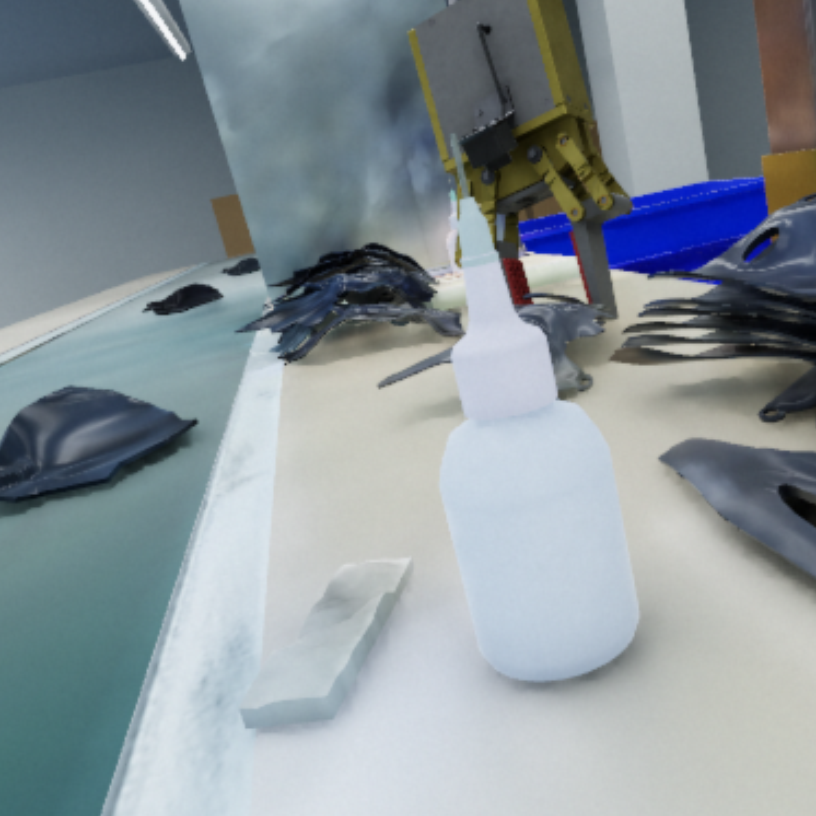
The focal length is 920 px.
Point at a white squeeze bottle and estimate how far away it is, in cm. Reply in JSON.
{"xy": [552, 495], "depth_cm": 19.2}
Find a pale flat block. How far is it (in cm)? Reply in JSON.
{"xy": [322, 683], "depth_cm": 21.5}
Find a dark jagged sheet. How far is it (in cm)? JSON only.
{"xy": [92, 447], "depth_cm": 56.7}
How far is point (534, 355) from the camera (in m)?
0.197
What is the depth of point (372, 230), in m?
1.156
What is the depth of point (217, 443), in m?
0.543
